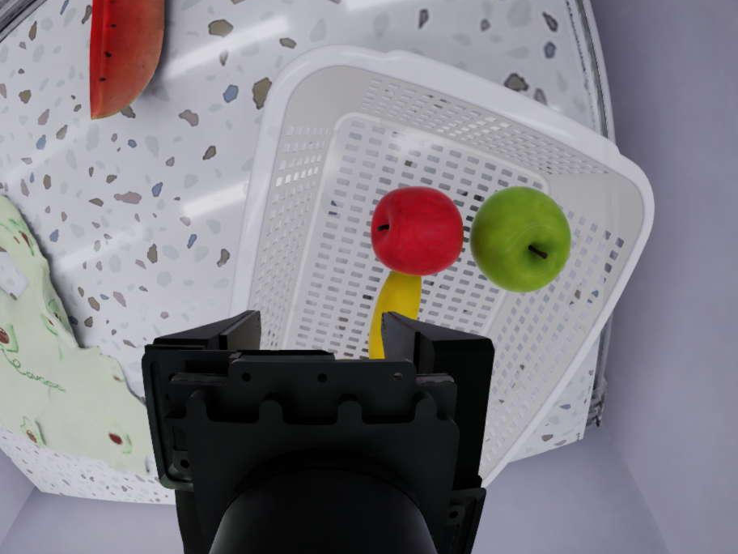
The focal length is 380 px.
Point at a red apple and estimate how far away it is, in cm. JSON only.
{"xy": [428, 241], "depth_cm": 24.4}
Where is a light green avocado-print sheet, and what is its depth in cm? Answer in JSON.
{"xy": [33, 389], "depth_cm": 43.1}
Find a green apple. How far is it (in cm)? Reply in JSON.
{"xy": [509, 230], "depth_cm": 23.5}
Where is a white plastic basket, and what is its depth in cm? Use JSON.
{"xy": [313, 104], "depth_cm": 21.2}
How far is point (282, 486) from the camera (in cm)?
7.7
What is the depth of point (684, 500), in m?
0.24
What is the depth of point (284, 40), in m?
0.25
